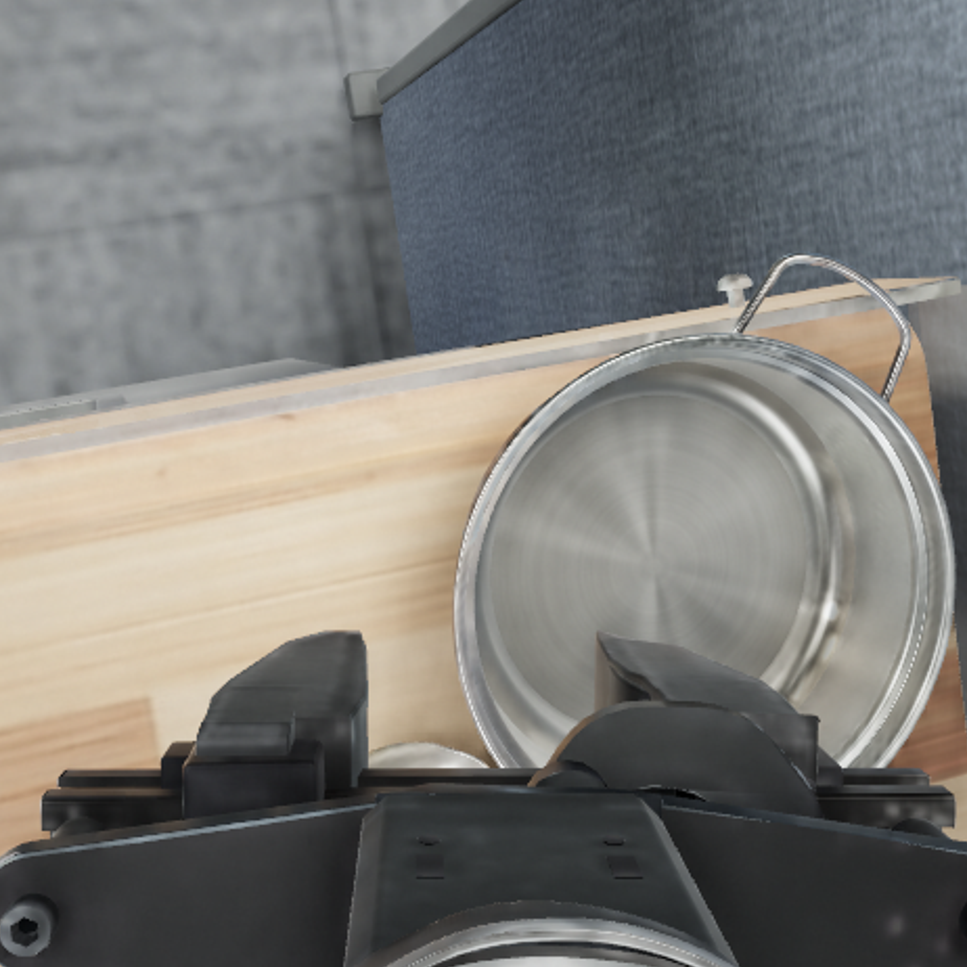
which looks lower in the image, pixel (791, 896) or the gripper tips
Pixel (791, 896)
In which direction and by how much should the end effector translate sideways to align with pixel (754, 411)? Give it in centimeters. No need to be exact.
6 to the right
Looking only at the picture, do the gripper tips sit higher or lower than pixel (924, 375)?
Lower
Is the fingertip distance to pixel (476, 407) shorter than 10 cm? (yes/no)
Yes
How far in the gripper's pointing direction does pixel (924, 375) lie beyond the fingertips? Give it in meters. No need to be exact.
0.09
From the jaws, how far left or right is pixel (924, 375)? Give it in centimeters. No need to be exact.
10 to the right
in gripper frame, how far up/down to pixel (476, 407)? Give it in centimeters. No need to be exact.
4 up
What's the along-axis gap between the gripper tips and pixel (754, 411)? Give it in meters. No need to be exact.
0.08
